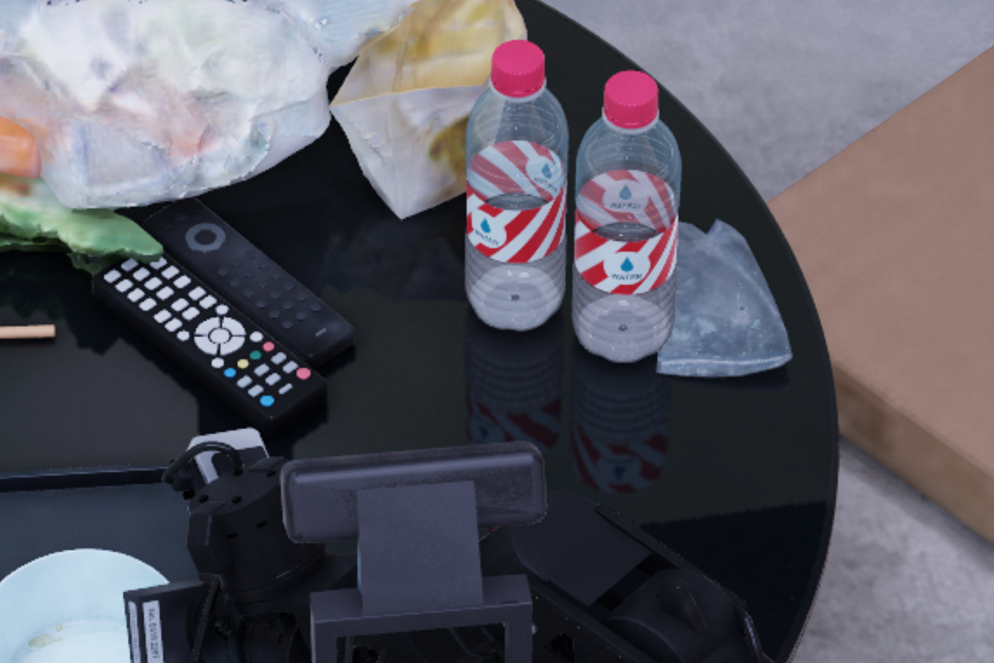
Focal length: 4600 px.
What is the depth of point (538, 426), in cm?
272.6
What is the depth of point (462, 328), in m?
2.783
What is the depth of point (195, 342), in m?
2.754
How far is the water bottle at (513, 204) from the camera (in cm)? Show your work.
True size ≈ 5.8 cm
Edges: (466, 204), (565, 204)
Apparent size = 565 - 466 = 99 px
Depth = focal length × true size / apparent size = 4600 × 5.8 / 99 = 269.5 cm
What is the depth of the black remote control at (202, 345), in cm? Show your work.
True size ≈ 5.0 cm
Edges: (184, 369), (233, 307)
Apparent size = √((233 - 184)² + (369 - 307)²) = 79 px
Depth = focal length × true size / apparent size = 4600 × 5.0 / 79 = 291.1 cm
